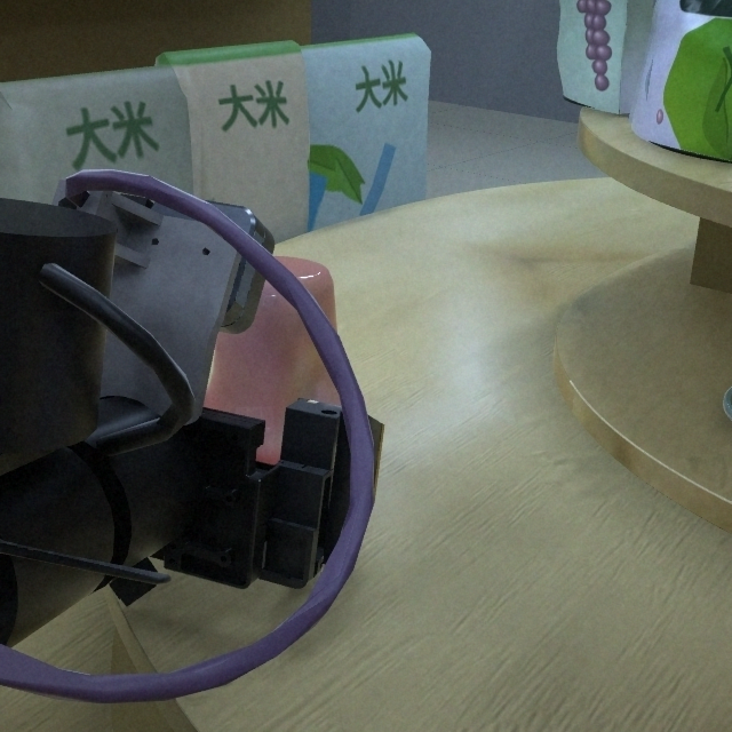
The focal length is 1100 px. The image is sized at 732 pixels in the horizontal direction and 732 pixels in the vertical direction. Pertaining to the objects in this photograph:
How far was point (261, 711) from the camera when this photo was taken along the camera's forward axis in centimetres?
37.1

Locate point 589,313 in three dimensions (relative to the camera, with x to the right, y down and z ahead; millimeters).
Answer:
(144, -34, 708)

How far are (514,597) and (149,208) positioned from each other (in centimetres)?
20.7

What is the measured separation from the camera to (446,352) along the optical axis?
2.220 feet

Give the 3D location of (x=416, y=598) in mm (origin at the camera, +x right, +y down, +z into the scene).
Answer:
(20, 92, 435)

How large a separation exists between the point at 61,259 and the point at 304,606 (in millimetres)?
107

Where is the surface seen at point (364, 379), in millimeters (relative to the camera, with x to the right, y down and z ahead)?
(-1, 8, 635)

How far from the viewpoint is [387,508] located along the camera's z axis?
49.9 cm

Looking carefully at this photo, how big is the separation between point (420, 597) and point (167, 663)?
103 millimetres

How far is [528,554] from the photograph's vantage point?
0.468 metres

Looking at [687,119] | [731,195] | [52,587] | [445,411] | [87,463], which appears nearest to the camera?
[52,587]

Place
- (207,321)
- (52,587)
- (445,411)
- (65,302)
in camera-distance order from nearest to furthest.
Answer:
(65,302) < (52,587) < (207,321) < (445,411)

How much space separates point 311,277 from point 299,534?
0.448ft

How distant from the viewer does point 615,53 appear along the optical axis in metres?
0.608

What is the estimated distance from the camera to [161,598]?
0.429 metres

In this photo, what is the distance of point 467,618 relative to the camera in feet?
1.391

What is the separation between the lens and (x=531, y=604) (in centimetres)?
43.4

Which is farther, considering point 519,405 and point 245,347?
point 519,405

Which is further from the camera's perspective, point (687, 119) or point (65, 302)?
point (687, 119)

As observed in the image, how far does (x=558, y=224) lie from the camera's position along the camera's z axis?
0.964 meters

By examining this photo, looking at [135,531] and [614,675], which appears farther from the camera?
[614,675]

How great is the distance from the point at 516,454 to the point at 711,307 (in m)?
0.248

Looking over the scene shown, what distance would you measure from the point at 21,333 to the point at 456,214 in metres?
0.738
